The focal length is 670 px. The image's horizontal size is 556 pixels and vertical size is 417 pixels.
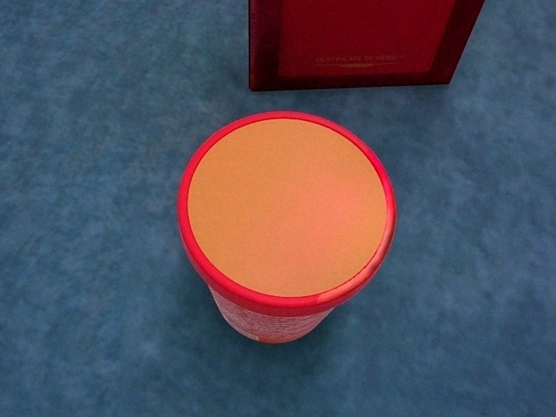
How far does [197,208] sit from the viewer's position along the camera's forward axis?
33.5cm

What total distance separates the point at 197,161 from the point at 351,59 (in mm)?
199

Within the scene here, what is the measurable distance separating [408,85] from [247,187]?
0.788 feet

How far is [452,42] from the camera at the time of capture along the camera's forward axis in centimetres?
49.1

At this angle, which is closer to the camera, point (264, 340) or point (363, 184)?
point (363, 184)

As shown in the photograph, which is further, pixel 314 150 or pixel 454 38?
pixel 454 38

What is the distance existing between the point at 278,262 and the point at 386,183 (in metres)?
0.07

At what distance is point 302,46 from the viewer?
482 millimetres

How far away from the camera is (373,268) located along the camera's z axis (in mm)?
326

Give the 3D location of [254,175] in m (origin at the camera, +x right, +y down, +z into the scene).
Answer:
(-0.012, -0.017, 0.345)

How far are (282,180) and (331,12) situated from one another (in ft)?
0.53

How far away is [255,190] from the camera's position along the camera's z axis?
342mm

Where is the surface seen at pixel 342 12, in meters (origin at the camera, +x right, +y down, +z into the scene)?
(0.043, -0.131, 0.454)

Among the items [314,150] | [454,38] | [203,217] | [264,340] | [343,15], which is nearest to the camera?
[203,217]

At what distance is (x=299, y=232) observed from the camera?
333 millimetres

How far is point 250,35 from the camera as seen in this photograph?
18.57 inches

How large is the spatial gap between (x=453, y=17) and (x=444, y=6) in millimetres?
15

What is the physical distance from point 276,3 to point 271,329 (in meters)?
0.21

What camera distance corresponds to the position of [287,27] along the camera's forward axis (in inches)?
18.23

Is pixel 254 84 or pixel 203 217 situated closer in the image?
pixel 203 217

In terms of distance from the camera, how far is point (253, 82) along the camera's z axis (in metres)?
0.52

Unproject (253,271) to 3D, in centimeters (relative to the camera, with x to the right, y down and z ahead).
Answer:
(-1.2, 3.0, 32.2)

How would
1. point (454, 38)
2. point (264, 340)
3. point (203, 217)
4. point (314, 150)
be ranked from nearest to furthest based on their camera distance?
1. point (203, 217)
2. point (314, 150)
3. point (264, 340)
4. point (454, 38)
